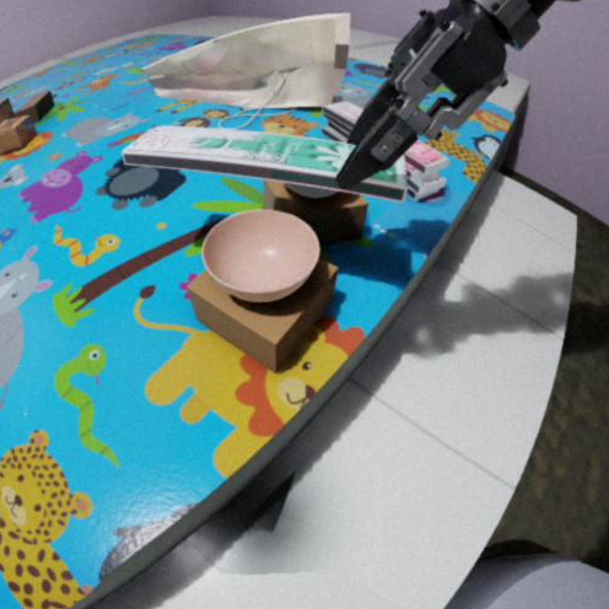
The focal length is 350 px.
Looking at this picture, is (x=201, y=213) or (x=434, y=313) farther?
(x=434, y=313)

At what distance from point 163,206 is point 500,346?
568mm

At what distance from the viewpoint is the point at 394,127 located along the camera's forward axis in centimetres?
15.7

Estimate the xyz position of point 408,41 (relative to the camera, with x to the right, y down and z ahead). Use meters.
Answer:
(0.070, -0.159, 0.163)

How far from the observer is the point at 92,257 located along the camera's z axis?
0.312m

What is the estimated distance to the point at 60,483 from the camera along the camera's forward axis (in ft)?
0.597

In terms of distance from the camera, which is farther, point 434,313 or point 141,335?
point 434,313

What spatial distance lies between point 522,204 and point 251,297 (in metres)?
0.918

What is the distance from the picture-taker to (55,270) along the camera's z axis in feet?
0.973

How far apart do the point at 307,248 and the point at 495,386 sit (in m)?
0.435

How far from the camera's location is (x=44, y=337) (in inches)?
9.84

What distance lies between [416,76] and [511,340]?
554mm

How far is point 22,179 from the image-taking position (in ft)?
1.316

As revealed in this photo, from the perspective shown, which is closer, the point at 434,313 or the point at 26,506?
the point at 26,506

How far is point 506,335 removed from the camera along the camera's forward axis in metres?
0.552

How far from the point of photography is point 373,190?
0.205 meters

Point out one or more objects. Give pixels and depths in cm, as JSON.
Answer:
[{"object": "white bag", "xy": [278, 60], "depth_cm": 54.0}, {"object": "brown block", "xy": [21, 134], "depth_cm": 45.3}]

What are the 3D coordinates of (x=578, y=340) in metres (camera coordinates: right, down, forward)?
(0.808, 0.141, 0.798)
